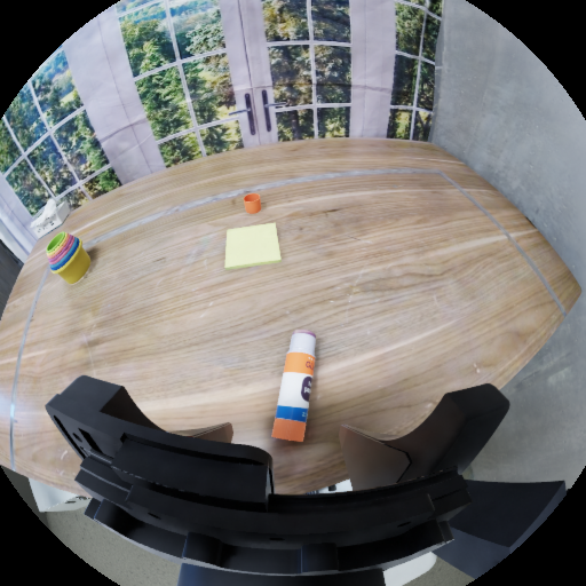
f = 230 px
Guess how far the white socket box at (x=60, y=210) is from the lens. 0.427m.
Guess how far the surface at (x=340, y=361) is from the lens. 0.228m.
Guess how far the surface at (x=134, y=290) is from the lens. 0.289m.
Guess how far the surface at (x=349, y=195) is from the lens. 0.401m.
Guess how far the surface at (x=342, y=136) is from the lens. 0.622m.
Guess how far the surface at (x=206, y=235) is from the lens. 0.346m.
